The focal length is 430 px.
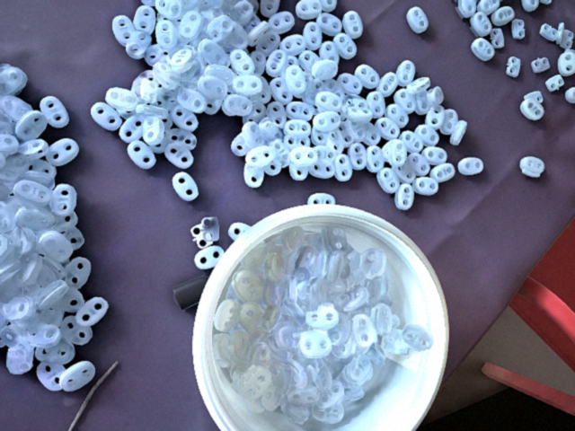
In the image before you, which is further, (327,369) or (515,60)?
(515,60)

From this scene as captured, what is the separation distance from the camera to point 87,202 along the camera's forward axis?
1.024 ft

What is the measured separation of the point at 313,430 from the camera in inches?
12.00

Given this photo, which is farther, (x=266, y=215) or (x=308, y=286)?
(x=266, y=215)

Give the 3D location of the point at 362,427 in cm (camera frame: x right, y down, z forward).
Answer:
(5.1, 14.5, 29.5)

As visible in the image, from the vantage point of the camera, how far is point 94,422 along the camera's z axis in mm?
302

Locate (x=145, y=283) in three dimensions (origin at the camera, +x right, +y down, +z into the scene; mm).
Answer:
(-104, 50, 317)

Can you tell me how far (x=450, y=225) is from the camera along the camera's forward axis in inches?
15.05

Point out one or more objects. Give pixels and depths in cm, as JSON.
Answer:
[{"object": "white cord lock shell", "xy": [525, 110], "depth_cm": 40.3}]

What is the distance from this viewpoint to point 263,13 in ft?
1.152

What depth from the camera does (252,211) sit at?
34.0 cm

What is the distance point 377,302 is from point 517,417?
694 millimetres

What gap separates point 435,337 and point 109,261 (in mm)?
235

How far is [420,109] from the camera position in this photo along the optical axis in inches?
14.78

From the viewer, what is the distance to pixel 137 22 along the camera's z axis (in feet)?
1.060

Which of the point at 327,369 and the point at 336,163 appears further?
the point at 336,163

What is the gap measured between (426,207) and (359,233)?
0.107 m

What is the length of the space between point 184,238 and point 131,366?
0.099m
